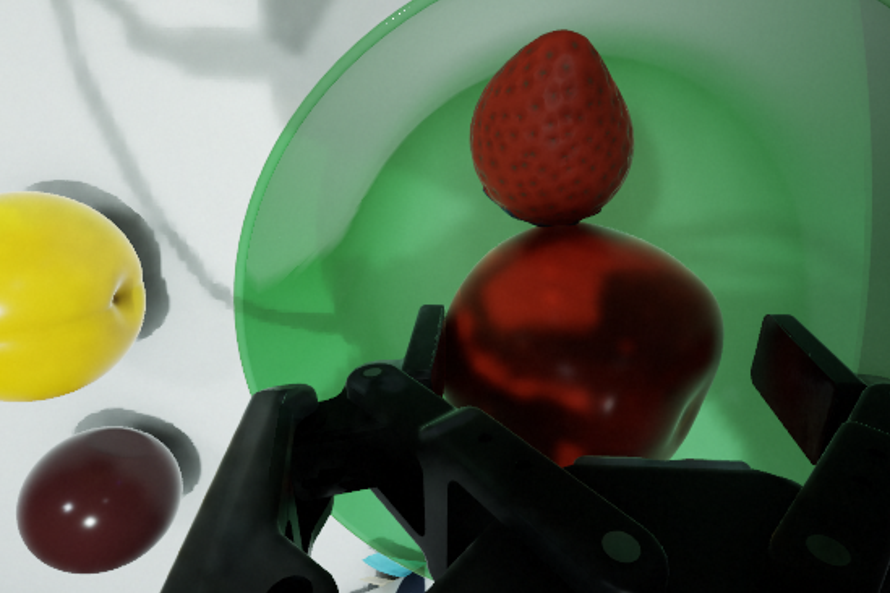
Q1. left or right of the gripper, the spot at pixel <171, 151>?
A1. Left

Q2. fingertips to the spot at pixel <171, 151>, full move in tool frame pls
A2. Left: 13.2 cm, up: 4.3 cm and forward: 2.8 cm

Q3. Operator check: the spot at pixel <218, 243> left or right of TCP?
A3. Left

